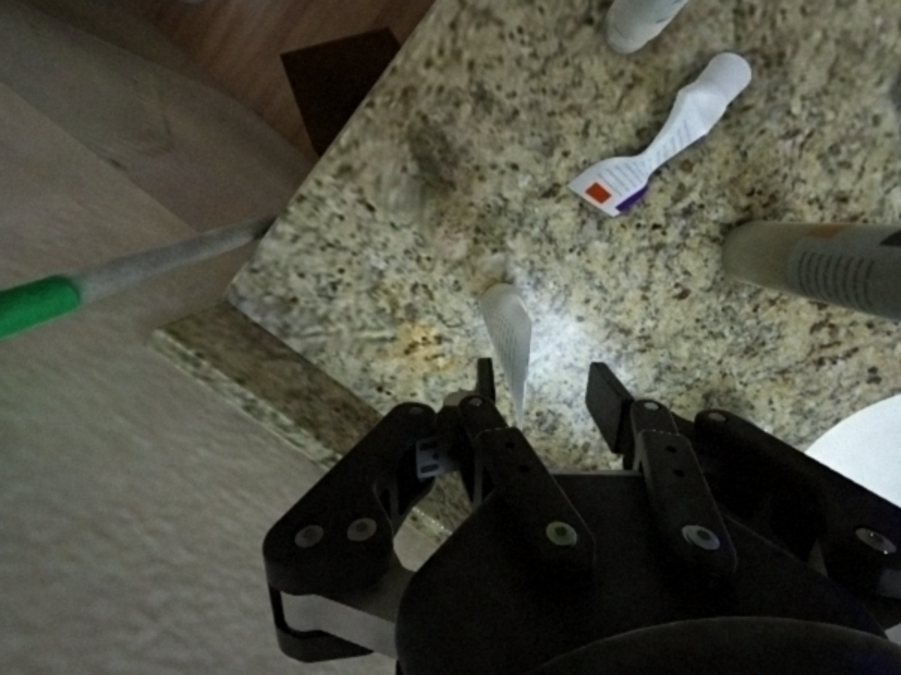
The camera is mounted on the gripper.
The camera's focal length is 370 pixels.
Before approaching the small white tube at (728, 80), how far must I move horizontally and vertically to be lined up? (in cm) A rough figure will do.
right 14 cm, then up 16 cm
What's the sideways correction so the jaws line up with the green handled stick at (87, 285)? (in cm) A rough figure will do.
left 23 cm
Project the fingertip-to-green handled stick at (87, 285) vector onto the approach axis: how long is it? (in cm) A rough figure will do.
~3 cm
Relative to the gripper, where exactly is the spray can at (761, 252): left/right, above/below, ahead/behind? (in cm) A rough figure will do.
right 18 cm, then up 4 cm, then forward 12 cm
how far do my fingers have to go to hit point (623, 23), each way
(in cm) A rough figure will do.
right 7 cm, then up 19 cm, then forward 13 cm
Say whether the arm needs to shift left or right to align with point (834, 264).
right
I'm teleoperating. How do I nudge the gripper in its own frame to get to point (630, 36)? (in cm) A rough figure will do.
right 8 cm, then up 18 cm, then forward 14 cm
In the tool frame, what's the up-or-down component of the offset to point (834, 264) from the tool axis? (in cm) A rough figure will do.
up 4 cm
